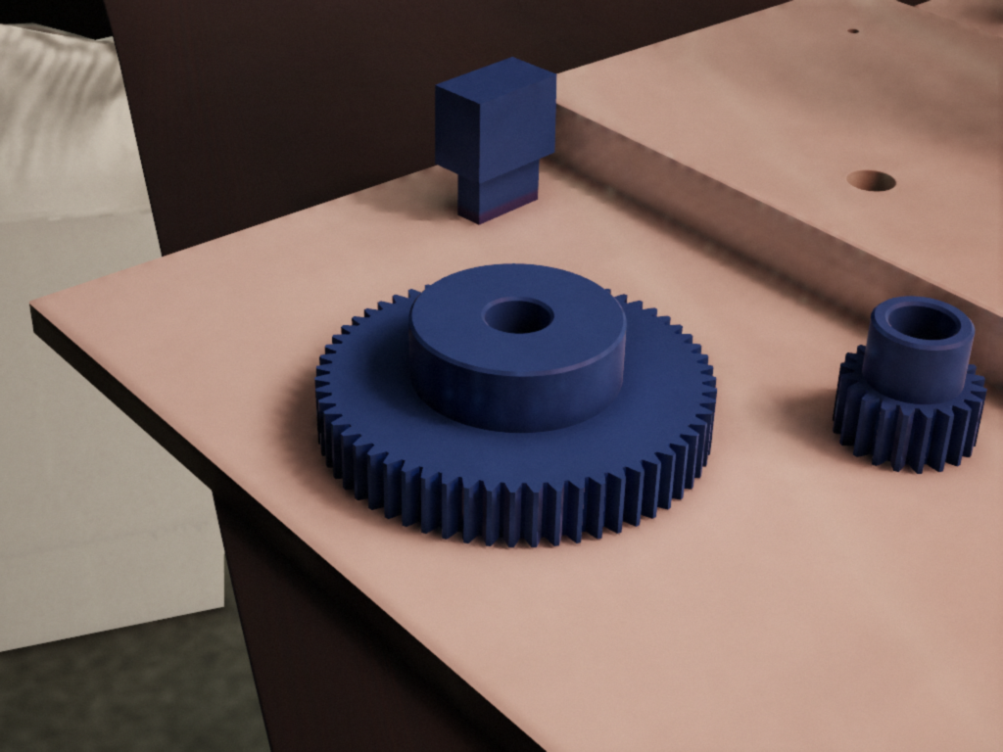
The width of the small blue gear is 2 cm.
Measured from the camera, the small blue gear is 25 cm away.
From where the picture was taken, the blue rectangular block is about 31 cm away.
